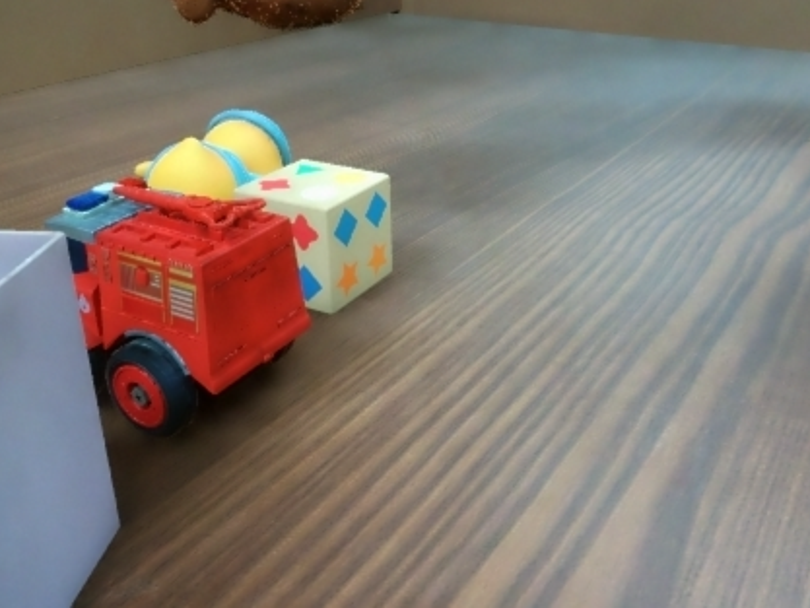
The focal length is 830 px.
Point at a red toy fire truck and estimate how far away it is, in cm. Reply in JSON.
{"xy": [148, 267], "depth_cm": 25.8}
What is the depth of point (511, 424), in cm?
28.6
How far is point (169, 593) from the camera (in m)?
0.217
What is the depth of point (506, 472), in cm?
26.3
